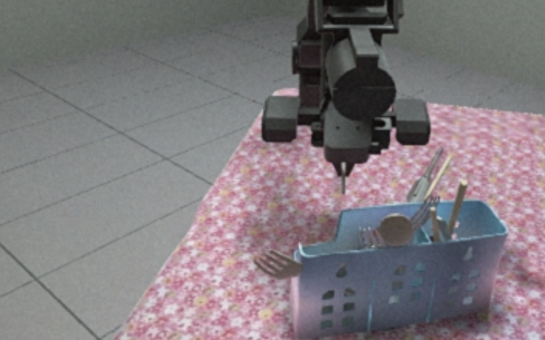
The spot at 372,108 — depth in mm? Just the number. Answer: 465
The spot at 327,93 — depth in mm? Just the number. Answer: 540
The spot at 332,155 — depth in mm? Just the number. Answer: 531
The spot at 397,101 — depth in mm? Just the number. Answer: 592
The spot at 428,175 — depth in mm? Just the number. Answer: 746
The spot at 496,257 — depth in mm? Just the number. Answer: 486
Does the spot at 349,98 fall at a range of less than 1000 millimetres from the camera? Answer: Yes.
